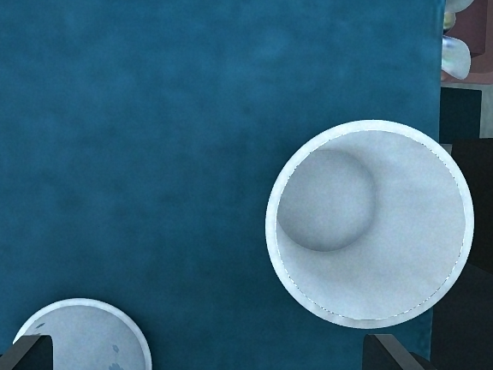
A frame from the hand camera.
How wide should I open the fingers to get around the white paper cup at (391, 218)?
0.073 m
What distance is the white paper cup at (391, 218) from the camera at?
0.232 m
